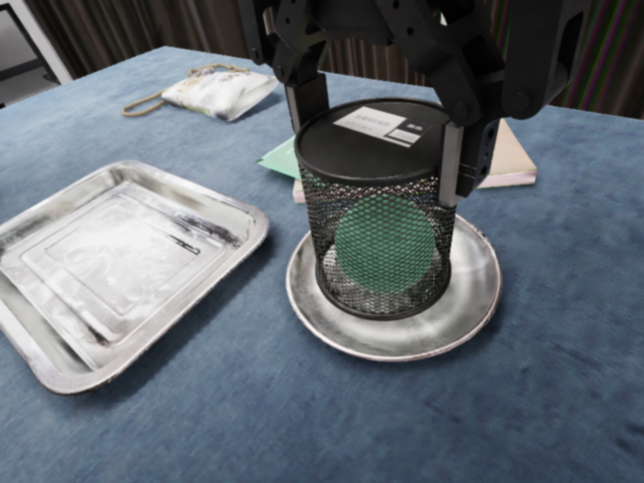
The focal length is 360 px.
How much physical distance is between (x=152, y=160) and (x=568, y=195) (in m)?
0.43

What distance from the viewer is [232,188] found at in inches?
14.31

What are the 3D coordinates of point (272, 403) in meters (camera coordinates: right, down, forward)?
(-0.027, 0.090, 0.200)

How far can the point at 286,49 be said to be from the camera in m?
0.17

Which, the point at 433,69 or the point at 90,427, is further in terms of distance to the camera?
the point at 90,427

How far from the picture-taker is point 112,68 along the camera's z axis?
777 millimetres

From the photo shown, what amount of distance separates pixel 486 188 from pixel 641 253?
111mm

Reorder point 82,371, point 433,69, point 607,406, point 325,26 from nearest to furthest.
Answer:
point 433,69
point 325,26
point 607,406
point 82,371

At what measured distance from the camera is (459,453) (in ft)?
0.56

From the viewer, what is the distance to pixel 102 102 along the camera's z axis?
2.040 ft

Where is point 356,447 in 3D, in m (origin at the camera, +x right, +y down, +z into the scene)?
(0.017, 0.102, 0.178)

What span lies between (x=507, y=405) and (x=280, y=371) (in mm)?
122

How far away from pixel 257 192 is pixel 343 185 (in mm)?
213

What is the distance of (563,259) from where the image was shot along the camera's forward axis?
23.8cm

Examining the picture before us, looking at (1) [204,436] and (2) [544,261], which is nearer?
(1) [204,436]

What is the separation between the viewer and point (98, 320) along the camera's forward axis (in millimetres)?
263

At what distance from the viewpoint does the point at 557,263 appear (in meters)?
0.24

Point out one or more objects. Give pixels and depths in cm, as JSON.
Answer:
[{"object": "beige rope", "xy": [138, 114], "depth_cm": 54.2}, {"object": "tray", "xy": [58, 261], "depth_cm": 32.2}, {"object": "mesh holder", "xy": [369, 153], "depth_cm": 16.5}, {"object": "white snack bag", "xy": [220, 92], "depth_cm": 47.5}]
